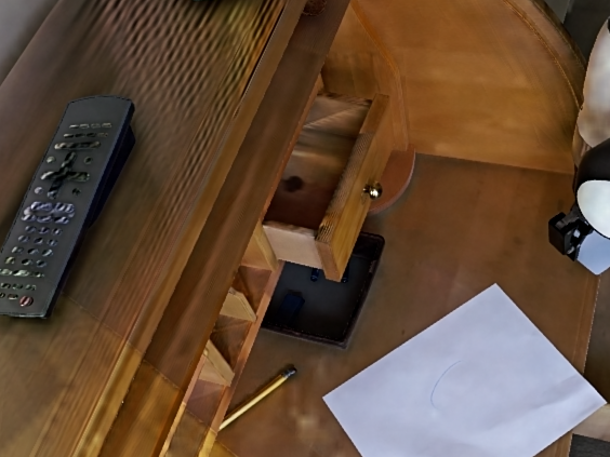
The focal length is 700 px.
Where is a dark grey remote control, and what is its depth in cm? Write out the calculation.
Position in the image: (51, 223)
Edges: (11, 316), (114, 95)
Apparent size = sqrt((114 - 11)^2 + (316 - 95)^2) = 244 px
Real size ≈ 19.2 cm
Depth = focal length * real size / apparent size = 700 * 19.2 / 244 = 55.1 cm
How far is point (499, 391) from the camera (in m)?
0.87
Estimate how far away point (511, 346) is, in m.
0.90
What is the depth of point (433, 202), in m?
1.02
